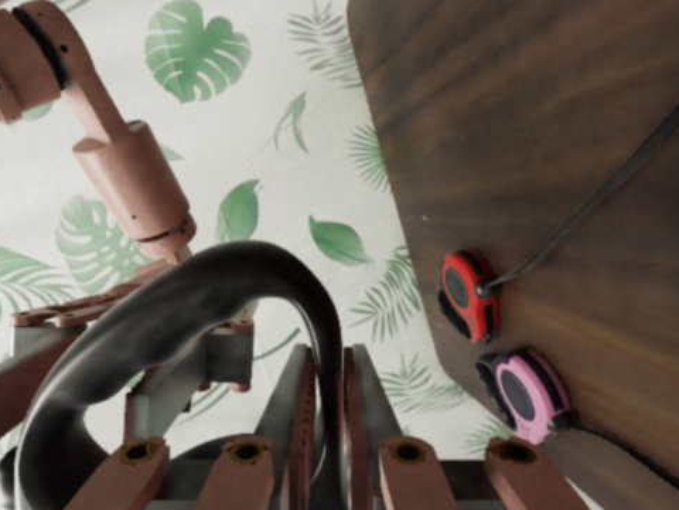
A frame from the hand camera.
Figure out the depth difference between the pink retractable leash housing seen at [514, 383] and the closer surface at [671, 465]
Answer in mm. Number only.
111
Tell me how far into the scene the red retractable leash housing seen at [474, 292] sits, measured from the camera. Answer in mm. Number only.
417
Estimate the true distance between the pink retractable leash housing seen at [514, 383] and the surface at [48, 344]. Answer in mm. Number only.
379
I'd like to know which is nearer the camera: the surface at [596, 220] or the surface at [262, 441].
surface at [262, 441]
